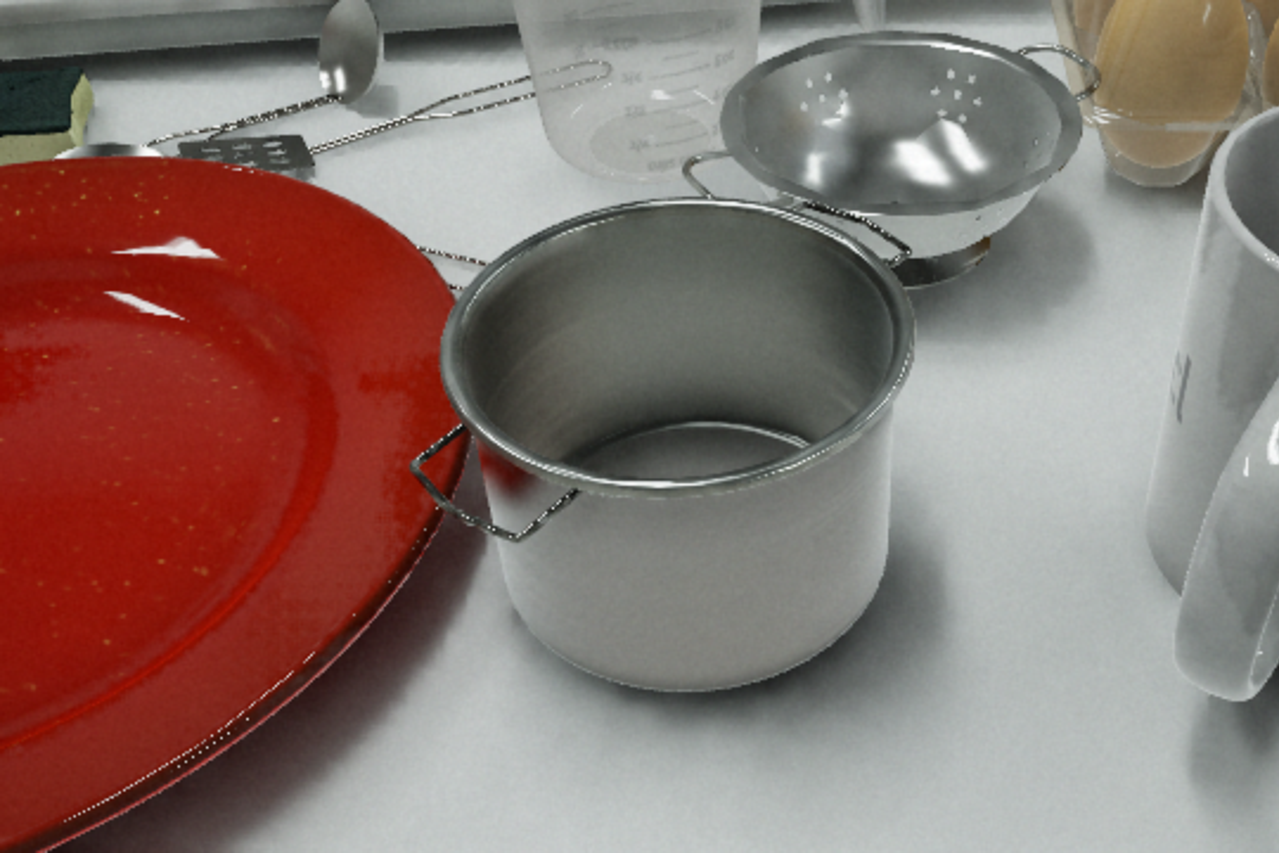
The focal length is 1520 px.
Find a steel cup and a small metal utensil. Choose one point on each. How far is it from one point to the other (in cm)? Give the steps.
Steel cup: pixel (638, 520), depth ~ 28.9 cm
Small metal utensil: pixel (354, 53), depth ~ 52.6 cm
Offset in the image plane ~ 18.8 cm
Depth offset = 52.6 - 28.9 = 23.7 cm
Straight-line distance = sqrt(offset in the image plane**2 + depth offset**2) = sqrt(18.8**2 + 23.7**2) = 30.3 cm
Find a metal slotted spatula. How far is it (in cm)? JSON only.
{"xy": [297, 150], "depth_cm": 49.3}
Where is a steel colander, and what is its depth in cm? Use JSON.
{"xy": [901, 157], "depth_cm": 46.5}
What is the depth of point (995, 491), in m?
0.370
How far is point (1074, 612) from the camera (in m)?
0.340
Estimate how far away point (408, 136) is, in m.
0.504
